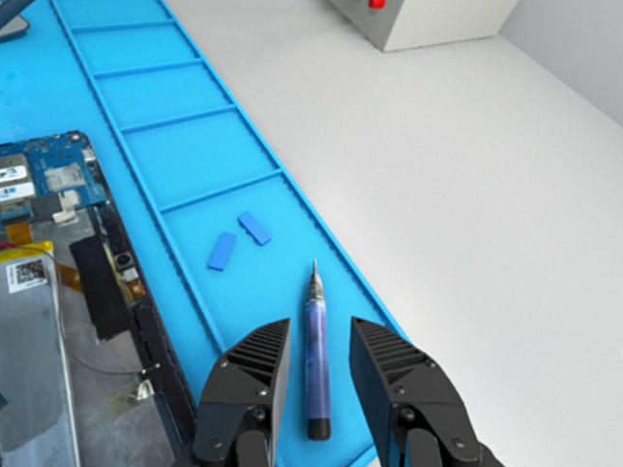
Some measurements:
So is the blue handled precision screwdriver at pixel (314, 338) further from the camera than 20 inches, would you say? nope
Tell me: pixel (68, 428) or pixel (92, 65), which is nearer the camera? pixel (68, 428)
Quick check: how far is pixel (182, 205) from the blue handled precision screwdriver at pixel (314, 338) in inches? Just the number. 4.6
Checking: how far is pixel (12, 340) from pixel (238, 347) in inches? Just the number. 4.1
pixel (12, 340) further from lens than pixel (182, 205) nope
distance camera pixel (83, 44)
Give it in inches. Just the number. 10.7
